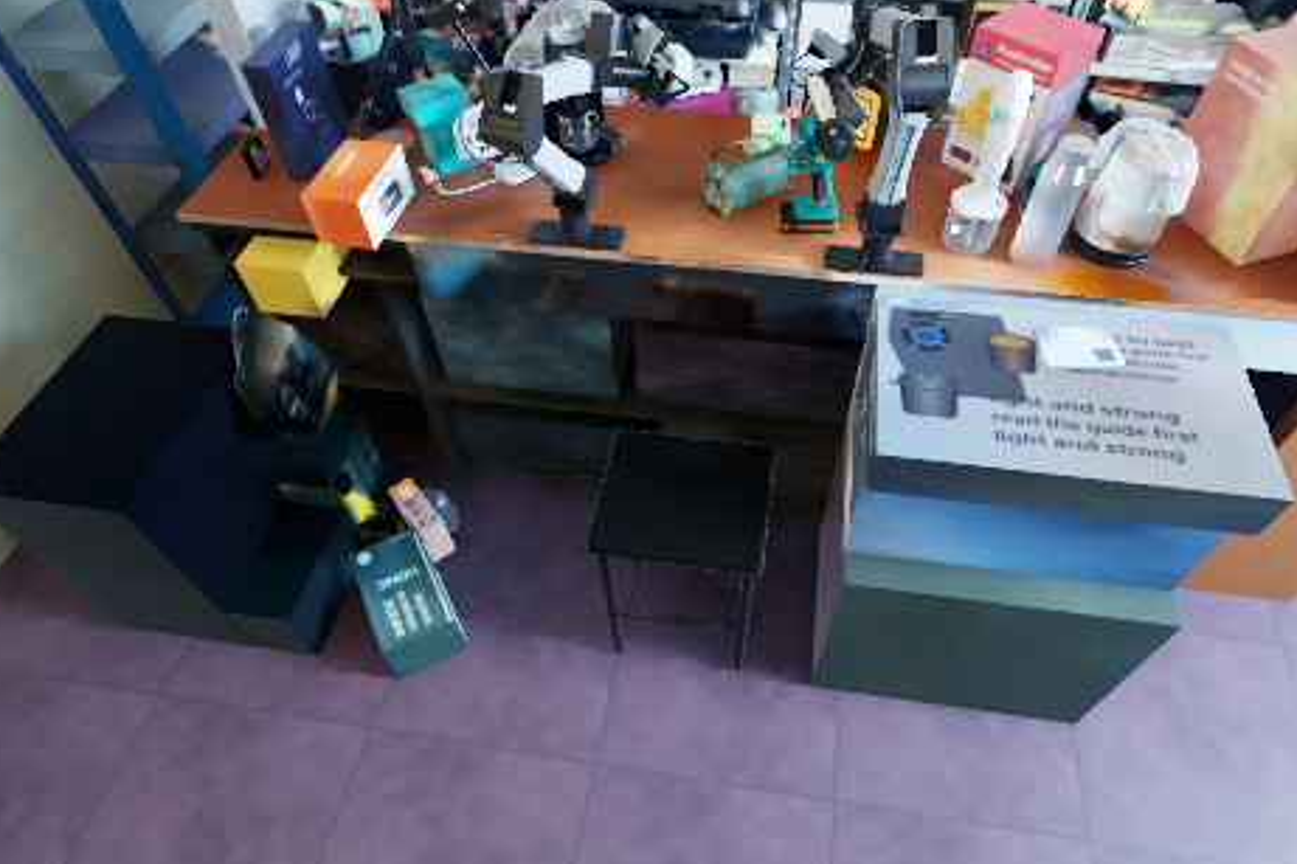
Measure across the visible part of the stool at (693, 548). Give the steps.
True span ≈ 39.1 cm
Endpoints: (588, 533), (765, 559)
Apparent span = √((765 - 588)² + (559 - 533)²) = 179 px
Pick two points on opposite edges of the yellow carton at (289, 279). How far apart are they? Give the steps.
True span ≈ 16.9 cm
Endpoints: (286, 314), (294, 239)
Apparent span = √((294 - 286)² + (314 - 239)²) = 75 px
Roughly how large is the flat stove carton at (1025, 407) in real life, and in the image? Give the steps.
True span ≈ 69.7 cm
Endpoints: (866, 390), (1268, 434)
Apparent span = √((1268 - 866)² + (434 - 390)²) = 404 px
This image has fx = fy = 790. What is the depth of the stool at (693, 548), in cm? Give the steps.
Distance from the camera = focal length · true span / apparent span = 790 · 39.1 / 179 = 172.6 cm
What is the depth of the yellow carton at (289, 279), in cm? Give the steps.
Distance from the camera = focal length · true span / apparent span = 790 · 16.9 / 75 = 178.0 cm
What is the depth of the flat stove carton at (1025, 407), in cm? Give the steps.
Distance from the camera = focal length · true span / apparent span = 790 · 69.7 / 404 = 136.3 cm
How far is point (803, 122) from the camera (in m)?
1.50
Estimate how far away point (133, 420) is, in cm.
182.5
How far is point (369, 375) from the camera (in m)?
2.22
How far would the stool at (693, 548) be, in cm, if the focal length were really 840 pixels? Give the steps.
Distance from the camera = focal length · true span / apparent span = 840 · 39.1 / 179 = 183.5 cm
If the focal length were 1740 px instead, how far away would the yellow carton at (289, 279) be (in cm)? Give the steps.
Distance from the camera = focal length · true span / apparent span = 1740 · 16.9 / 75 = 392.1 cm
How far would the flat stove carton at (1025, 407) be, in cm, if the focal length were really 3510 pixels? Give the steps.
Distance from the camera = focal length · true span / apparent span = 3510 · 69.7 / 404 = 605.6 cm
